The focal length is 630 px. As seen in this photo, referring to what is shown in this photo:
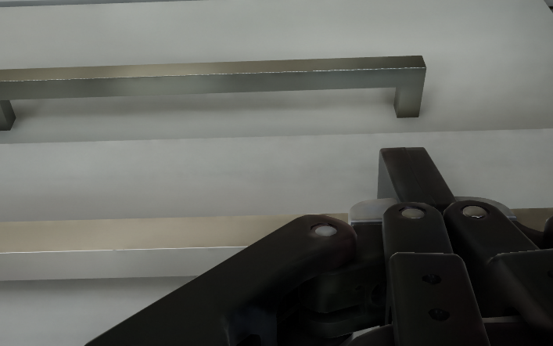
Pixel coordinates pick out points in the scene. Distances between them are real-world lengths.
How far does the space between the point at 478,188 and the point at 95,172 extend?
0.14 meters

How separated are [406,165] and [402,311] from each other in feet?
0.23

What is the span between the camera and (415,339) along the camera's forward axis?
0.08m

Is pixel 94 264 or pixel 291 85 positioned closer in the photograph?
pixel 94 264

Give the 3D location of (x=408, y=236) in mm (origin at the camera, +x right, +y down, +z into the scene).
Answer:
(24, 12, 117)

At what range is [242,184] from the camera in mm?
233

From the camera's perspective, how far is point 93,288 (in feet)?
0.65

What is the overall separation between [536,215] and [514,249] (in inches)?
2.74

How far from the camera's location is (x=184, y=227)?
174mm

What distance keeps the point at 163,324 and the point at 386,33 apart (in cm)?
34.9

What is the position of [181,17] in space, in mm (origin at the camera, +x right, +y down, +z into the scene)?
(-65, -107, 435)

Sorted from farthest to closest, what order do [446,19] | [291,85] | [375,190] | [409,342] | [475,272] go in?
[446,19] > [291,85] > [375,190] > [475,272] > [409,342]

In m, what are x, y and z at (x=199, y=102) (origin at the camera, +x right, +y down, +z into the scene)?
(-0.044, -0.040, 0.360)

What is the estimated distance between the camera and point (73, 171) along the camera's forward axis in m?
0.24

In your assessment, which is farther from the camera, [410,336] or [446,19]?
[446,19]

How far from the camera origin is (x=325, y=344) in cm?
12.5

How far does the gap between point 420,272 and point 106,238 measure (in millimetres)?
100

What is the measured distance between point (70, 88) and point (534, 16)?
11.92 inches

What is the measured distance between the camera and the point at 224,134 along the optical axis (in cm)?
33.8

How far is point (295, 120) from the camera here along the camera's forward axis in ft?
1.13

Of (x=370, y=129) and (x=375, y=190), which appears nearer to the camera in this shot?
(x=375, y=190)

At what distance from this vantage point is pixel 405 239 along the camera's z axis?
11.6 centimetres

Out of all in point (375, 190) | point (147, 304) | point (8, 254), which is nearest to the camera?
point (8, 254)
